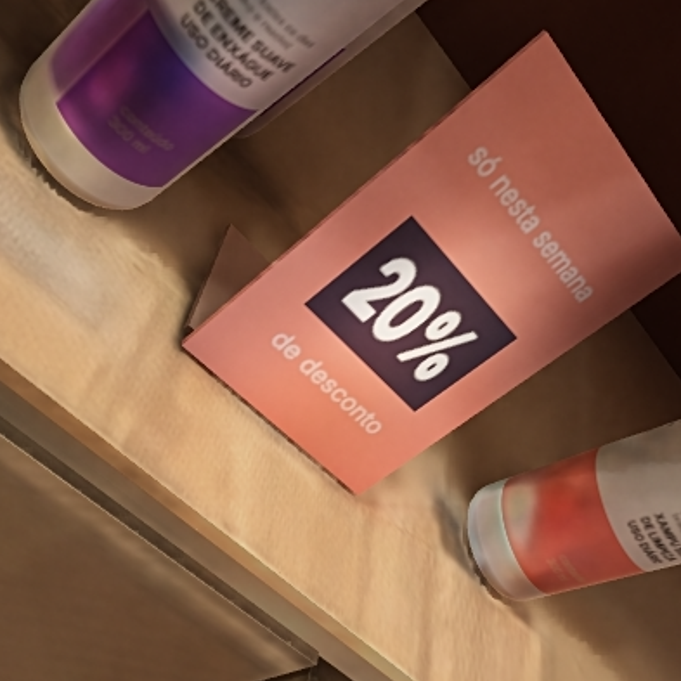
Can you tell how far the purple band bottle at pixel <113, 108> is from the camera? Answer: Approximately 25.5cm
Range to the sign at pixel <479, 229>? Answer: Approximately 28.7cm
Who's closer to the camera, the coral band bottle at pixel <543, 529> or pixel <177, 104>? Answer: Pixel <177, 104>
what depth is pixel <532, 70> at Answer: Approximately 26.3cm
In terms of depth, which comes first from the camera: pixel <324, 295> or pixel <302, 676>? Answer: Pixel <324, 295>
How far from the camera would you say pixel <383, 201> is? Answer: Approximately 27.7cm
what is distance of pixel <383, 252> to the camera Answer: Approximately 28.6cm
